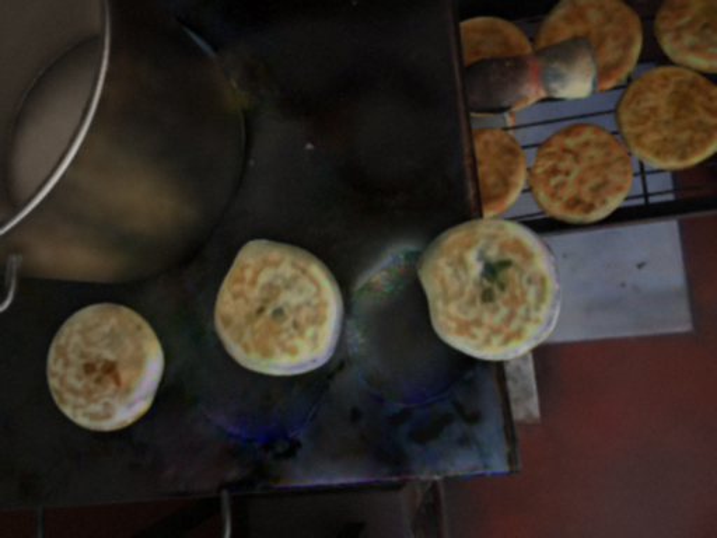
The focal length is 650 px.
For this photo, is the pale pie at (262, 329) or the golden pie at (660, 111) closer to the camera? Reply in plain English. The pale pie is nearer the lens.
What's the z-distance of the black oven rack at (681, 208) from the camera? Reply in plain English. Estimated at 760 mm.
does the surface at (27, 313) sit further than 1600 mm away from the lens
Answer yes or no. no
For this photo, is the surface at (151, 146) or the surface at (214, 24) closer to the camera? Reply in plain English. the surface at (151, 146)
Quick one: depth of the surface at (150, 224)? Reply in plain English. Somewhere near 532 mm.
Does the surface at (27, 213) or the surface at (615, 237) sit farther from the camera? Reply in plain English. I'd go with the surface at (615, 237).
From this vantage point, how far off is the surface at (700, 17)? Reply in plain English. That's 747 mm.
